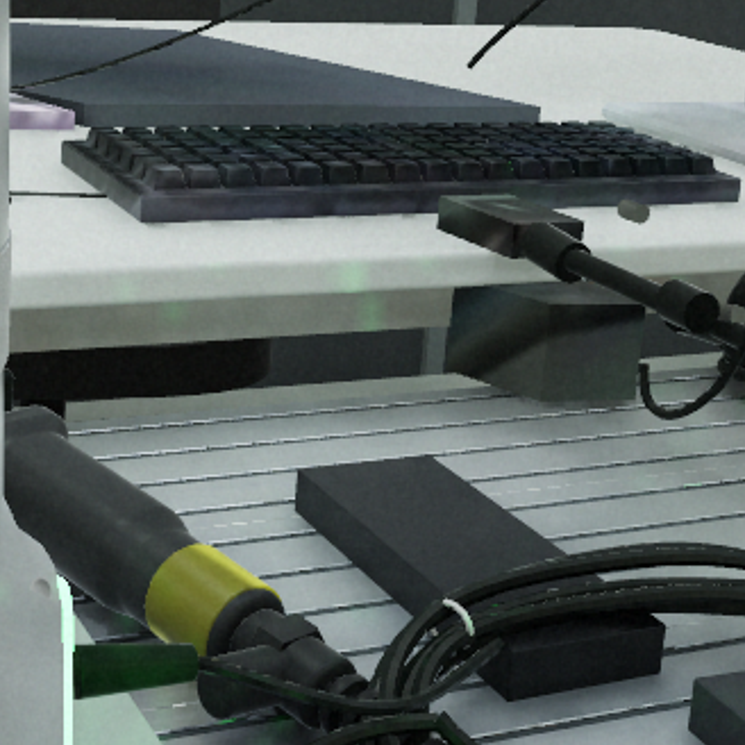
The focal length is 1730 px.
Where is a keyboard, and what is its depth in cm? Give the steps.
Location: (457, 164)
Edge pixels: (79, 177), (712, 159)
Apparent span = √((712 - 79)² + (177 - 159)²) = 633 px
Actual span ≈ 35.9 cm
Depth = focal length · actual span / apparent span = 1730 · 35.9 / 633 = 98.1 cm
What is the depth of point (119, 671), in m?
0.430
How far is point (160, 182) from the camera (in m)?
0.850
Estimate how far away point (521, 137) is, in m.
1.005
